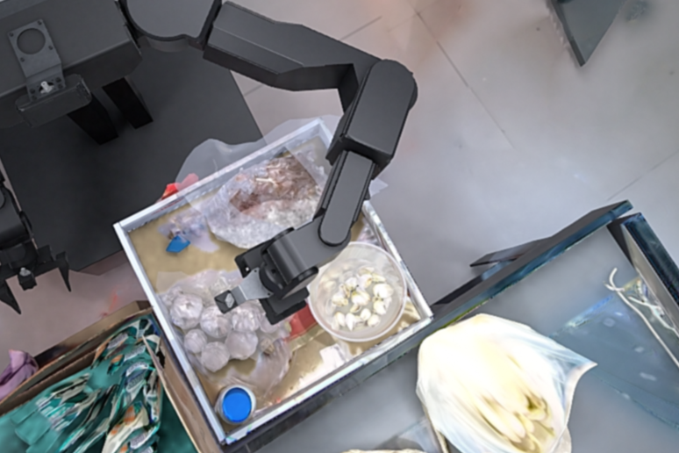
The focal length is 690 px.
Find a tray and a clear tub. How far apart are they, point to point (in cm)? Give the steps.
Tray: at (183, 358), depth ≈ 114.0 cm
Clear tub: at (383, 287), depth ≈ 116.2 cm
Offset in the image plane ≈ 34.9 cm
Depth offset = 116.2 - 114.0 = 2.2 cm
Distance = √(offset in the image plane² + depth offset²) = √(34.9² + 2.2²) = 35.0 cm
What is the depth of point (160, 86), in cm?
177.8
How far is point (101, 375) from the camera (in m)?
1.149
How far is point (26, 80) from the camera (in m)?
0.974
